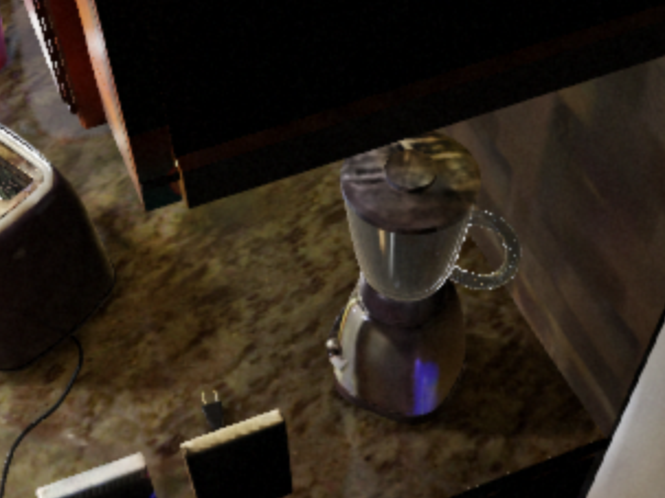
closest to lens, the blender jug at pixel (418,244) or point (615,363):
the blender jug at pixel (418,244)
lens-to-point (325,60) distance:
0.474 m
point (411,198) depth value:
0.788 m
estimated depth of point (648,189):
0.779 m
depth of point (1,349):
0.984 m
